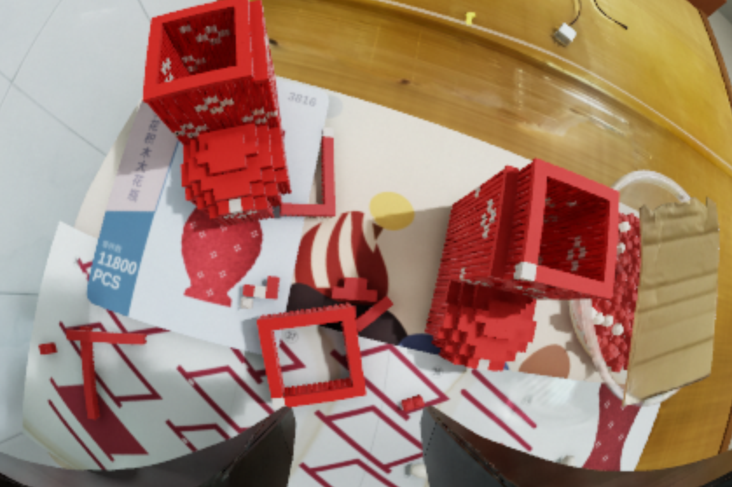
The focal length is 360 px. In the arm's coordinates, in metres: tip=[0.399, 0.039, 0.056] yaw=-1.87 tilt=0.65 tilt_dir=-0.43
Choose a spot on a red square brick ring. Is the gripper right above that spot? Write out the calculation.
Red square brick ring: pixel (346, 311)
Going straight down, the gripper lands at: (340, 348)
Error right in the picture ≈ 0.002 m
Error up in the picture ≈ 0.026 m
Picture right, in the arm's axes = (cos(yaw), sin(yaw)) = (cos(-1.87), sin(-1.87)) = (-0.295, -0.956)
Picture up, in the arm's axes = (-sin(yaw), cos(yaw)) = (0.956, -0.295)
Move = error right × picture right + error up × picture up = 0.002 × (-0.295, -0.956) + 0.026 × (0.956, -0.295) = (0.024, -0.010) m
Goal = tip + move = (0.399, 0.039) + (0.024, -0.010) = (0.423, 0.029) m
Length of the move = √(0.024² + (-0.010)²) = 0.026 m
Lined up (within 0.02 m)? 0.026 ≥ 0.02, so no
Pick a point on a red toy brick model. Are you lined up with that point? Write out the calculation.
Red toy brick model: pixel (233, 116)
Going straight down, the gripper lands at: (340, 348)
Error right in the picture ≈ -0.064 m
Error up in the picture ≈ 0.128 m
Picture right, in the arm's axes = (cos(yaw), sin(yaw)) = (cos(-1.87), sin(-1.87)) = (-0.295, -0.956)
Picture up, in the arm's axes = (-sin(yaw), cos(yaw)) = (0.956, -0.295)
Move = error right × picture right + error up × picture up = -0.064 × (-0.295, -0.956) + 0.128 × (0.956, -0.295) = (0.141, 0.023) m
Goal = tip + move = (0.399, 0.039) + (0.141, 0.023) = (0.540, 0.062) m
Length of the move = √(0.141² + 0.023²) = 0.143 m
Lined up (within 0.02 m)? 0.143 ≥ 0.02, so no
